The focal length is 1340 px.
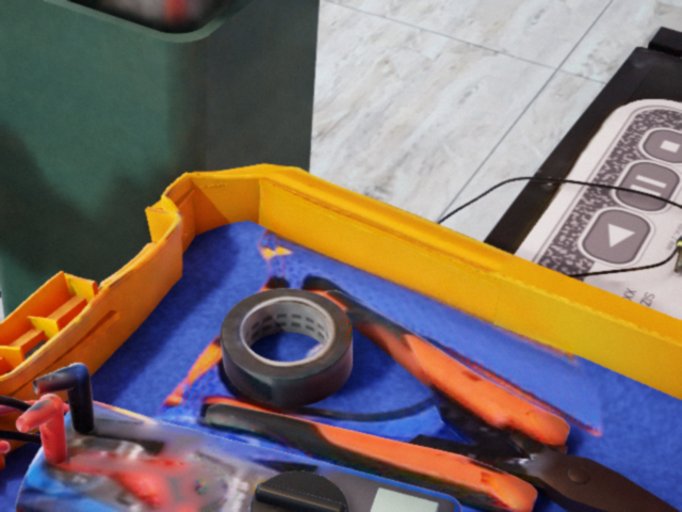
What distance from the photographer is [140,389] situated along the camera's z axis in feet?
1.819

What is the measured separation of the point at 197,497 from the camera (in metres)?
0.464

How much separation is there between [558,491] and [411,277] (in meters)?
0.126

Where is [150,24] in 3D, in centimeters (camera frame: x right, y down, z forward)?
(-9.1, -11.1, 64.7)

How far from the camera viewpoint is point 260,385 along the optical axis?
1.789 ft

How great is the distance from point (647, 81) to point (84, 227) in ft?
1.374

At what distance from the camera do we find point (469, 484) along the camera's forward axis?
0.518m

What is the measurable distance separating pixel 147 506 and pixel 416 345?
15.7 centimetres

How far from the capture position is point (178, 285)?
606 millimetres

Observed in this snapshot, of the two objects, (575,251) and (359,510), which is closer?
(359,510)

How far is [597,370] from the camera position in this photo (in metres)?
0.569

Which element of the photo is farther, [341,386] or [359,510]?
[341,386]

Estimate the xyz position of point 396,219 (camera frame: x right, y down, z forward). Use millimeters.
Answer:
(25, -16, 601)

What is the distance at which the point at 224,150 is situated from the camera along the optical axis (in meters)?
0.702

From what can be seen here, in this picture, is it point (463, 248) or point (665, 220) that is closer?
point (463, 248)

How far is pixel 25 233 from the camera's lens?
0.766 metres

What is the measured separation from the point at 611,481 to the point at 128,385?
199mm
